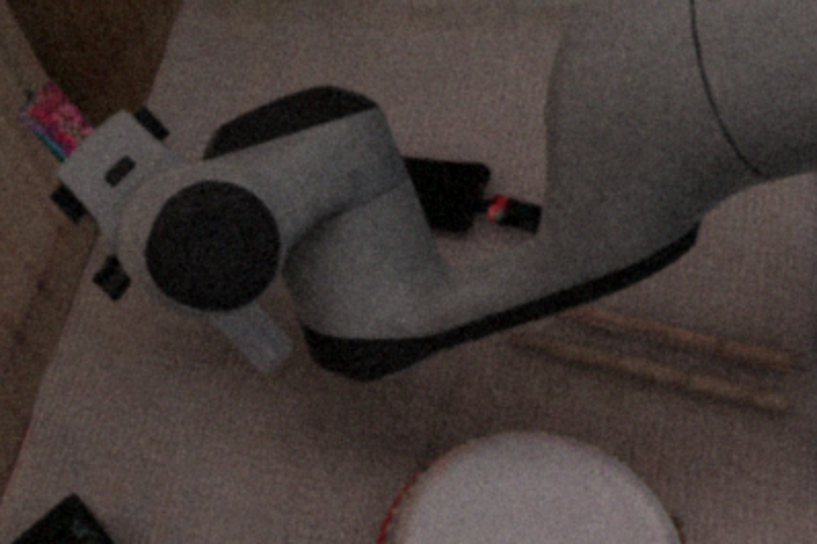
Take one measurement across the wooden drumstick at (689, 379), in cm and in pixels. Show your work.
Real size ≈ 24.2 cm
Edge pixels: (511, 336), (788, 404)
Size in pixels = √((788 − 511)² + (404 − 336)²) = 285 px
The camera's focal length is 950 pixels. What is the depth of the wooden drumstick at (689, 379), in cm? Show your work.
Depth = focal length × real size / size in pixels = 950 × 24.2 / 285 = 80.7 cm
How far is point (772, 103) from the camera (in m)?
0.338
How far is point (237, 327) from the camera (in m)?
0.845
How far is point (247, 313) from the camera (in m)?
0.844
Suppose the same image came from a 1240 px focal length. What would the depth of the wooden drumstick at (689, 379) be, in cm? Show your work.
Depth = focal length × real size / size in pixels = 1240 × 24.2 / 285 = 105.3 cm
